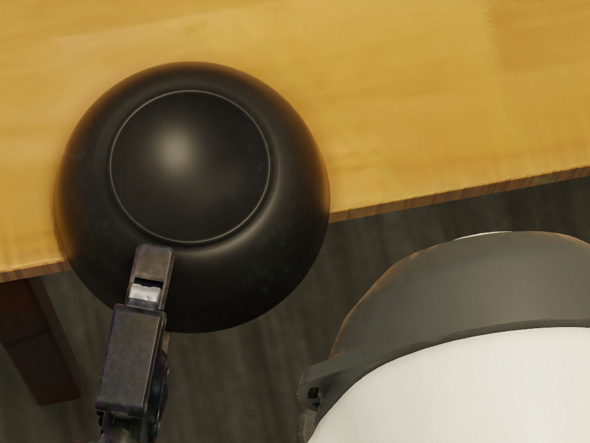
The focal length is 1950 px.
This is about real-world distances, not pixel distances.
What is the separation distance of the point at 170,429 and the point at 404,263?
4.140 ft

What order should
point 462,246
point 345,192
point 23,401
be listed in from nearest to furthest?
point 462,246, point 345,192, point 23,401

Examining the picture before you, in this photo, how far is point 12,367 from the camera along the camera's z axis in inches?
75.38

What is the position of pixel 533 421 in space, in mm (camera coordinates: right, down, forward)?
(76, 63, 617)

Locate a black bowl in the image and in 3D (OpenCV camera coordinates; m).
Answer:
[243,142], at (-0.030, -0.047, 1.149)

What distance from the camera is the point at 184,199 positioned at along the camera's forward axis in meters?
1.138

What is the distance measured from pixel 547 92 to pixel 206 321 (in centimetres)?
26.4

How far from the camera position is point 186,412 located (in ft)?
6.259

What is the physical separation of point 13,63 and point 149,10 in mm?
92

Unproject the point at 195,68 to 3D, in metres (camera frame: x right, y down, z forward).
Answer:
(-0.060, -0.092, 1.171)

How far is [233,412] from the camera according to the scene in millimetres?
1909

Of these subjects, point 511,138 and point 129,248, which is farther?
point 511,138

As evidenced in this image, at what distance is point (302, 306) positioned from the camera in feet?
6.360

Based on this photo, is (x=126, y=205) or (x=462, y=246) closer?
(x=462, y=246)

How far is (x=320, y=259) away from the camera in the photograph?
195.1 centimetres

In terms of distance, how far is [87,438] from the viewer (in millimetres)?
1899

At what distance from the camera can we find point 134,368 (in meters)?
1.053

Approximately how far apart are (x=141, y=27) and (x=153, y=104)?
0.326 feet
